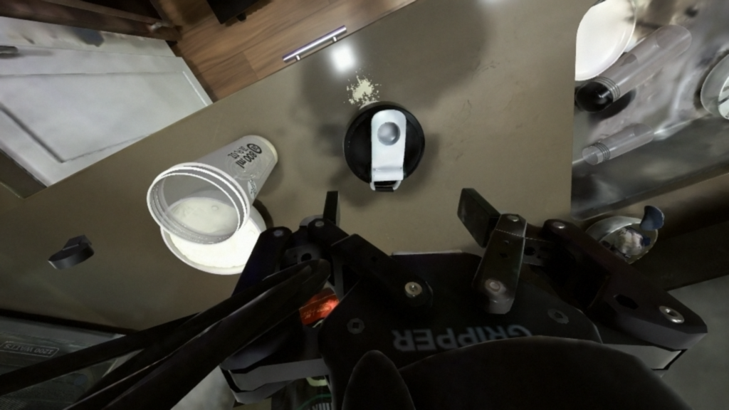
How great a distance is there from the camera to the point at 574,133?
61.6cm

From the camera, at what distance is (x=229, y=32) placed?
1070 millimetres

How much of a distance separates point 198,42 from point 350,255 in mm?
1452

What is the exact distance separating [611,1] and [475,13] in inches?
15.58

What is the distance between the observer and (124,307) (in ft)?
1.905

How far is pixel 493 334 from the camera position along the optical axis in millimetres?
67

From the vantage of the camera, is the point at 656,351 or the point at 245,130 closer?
the point at 656,351

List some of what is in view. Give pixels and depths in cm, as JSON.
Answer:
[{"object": "clear jar", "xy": [678, 36], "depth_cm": 46.4}, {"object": "metallic bar handle", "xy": [317, 42], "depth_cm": 43.2}, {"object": "white bowl", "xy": [174, 248], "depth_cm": 41.9}, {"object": "clear shaker", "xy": [204, 203], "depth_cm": 31.5}, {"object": "black lid", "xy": [369, 149], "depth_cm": 25.6}]

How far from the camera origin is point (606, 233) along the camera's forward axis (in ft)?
1.548

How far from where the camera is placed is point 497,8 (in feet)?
1.070

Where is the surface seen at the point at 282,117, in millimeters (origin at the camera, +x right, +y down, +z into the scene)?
(-131, -140, 382)

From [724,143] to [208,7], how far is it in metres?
1.694

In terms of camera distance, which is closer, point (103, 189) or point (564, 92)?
point (564, 92)

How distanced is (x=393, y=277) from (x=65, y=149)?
81.4 centimetres

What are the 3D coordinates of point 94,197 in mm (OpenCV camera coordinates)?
(-491, -14, 435)

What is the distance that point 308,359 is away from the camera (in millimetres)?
68

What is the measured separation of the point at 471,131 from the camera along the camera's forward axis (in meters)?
0.408

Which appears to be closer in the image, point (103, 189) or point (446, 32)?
point (446, 32)
